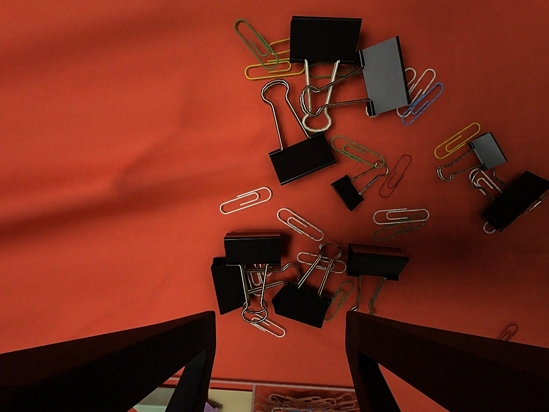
Report the depth value at the small black binder clip near (x=345, y=191). Tell me briefly.
Answer: About 0.162 m.
What's the distance from my viewpoint to the spot at pixel (x=100, y=255)? Answer in a sentence.
Answer: The depth is 0.178 m.
What depth does the camera see the spot at pixel (x=35, y=34) at? Answer in a sentence.
Answer: The spot at pixel (x=35, y=34) sits about 0.137 m away.
Who's closer to the camera, the spot at pixel (x=405, y=325) or the spot at pixel (x=17, y=272)? Answer in a sentence.
Answer: I'd say the spot at pixel (x=405, y=325).
